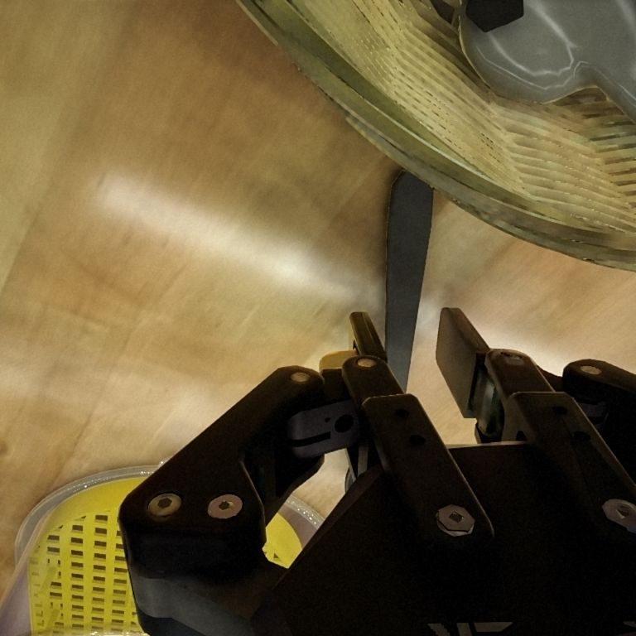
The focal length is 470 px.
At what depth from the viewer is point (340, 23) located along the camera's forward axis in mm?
82

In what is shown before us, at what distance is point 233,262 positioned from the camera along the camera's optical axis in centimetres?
16.3

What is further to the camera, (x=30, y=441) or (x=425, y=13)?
(x=30, y=441)

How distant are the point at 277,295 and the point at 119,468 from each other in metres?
0.12

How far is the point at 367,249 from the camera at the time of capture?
161 millimetres

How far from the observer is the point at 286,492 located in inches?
4.44

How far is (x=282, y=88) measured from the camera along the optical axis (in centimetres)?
13.3

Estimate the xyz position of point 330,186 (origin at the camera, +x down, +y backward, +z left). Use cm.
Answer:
(-4.1, -14.9, -0.4)

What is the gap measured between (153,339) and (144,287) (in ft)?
0.07

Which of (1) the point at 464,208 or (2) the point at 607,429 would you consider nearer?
(1) the point at 464,208

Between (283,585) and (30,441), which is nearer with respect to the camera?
(283,585)

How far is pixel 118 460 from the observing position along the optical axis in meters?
0.22

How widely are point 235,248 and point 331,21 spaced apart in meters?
0.09

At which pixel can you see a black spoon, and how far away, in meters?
(398,349), 0.171 meters

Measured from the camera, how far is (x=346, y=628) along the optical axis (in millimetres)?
62

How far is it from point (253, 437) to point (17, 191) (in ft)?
0.38

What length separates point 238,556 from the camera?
0.07m

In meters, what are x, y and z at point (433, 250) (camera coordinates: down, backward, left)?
(-0.023, -0.161, -0.039)
